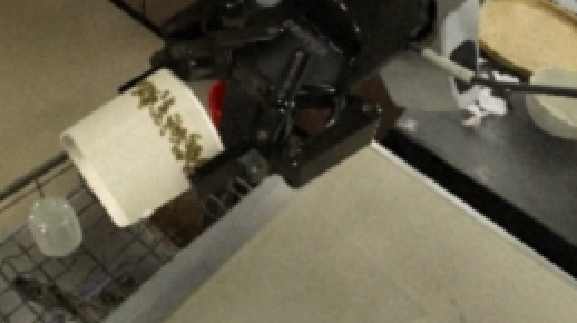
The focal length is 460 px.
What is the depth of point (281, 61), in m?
0.272
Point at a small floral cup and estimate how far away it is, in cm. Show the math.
Pixel: (154, 157)
Edge pixels: (89, 185), (203, 109)
Apparent size = √((203 − 89)² + (185 − 109)²) = 137 px
Physical size ≈ 6.8 cm
Distance = focal length × physical size / apparent size = 460 × 6.8 / 137 = 22.8 cm
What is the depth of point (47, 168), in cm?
75.5
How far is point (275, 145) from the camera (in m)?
0.246
